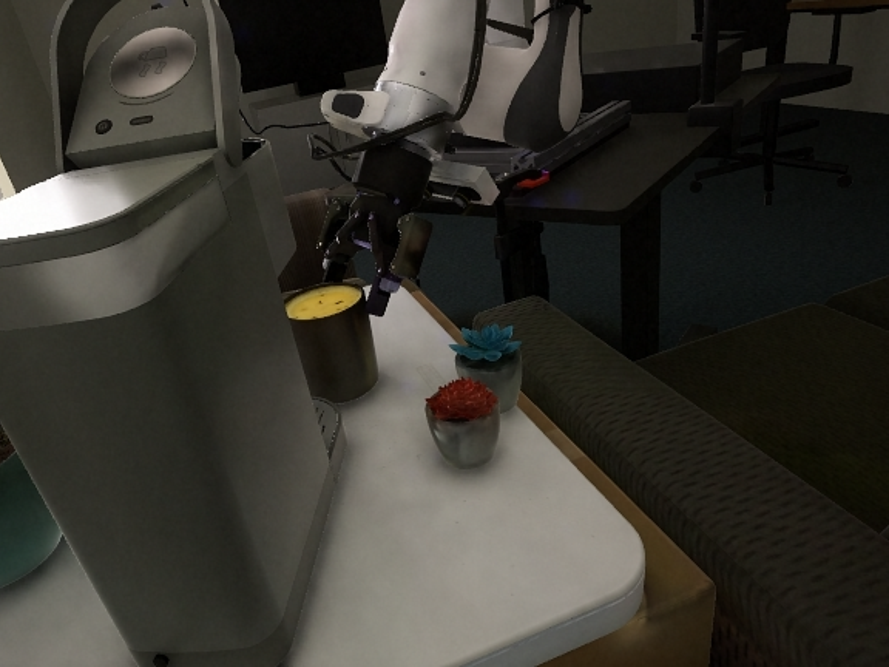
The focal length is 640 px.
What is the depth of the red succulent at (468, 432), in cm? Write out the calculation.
Actual span ≈ 7.6 cm
Endpoints: (455, 380), (477, 467)
Span in pixels = √((477 - 455)² + (467 - 380)²) = 90 px
Distance = focal length × actual span / span in pixels = 640 × 7.6 / 90 = 54.0 cm
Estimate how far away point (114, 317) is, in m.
0.28
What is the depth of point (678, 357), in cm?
105.9
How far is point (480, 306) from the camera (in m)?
2.35
